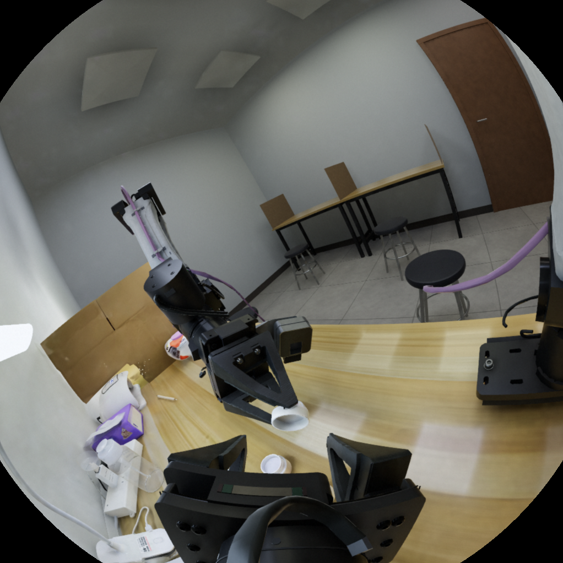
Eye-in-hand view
The z-distance from the camera to the clear pump bottle near <147, 473> is 0.24 m.
The actual distance between the clear pump bottle near <147, 473> and point <93, 337> is close to 0.54 m.
Between the white gel pot lid near <288, 421> and point <63, 419>, the more distant from the lens is point <63, 419>.
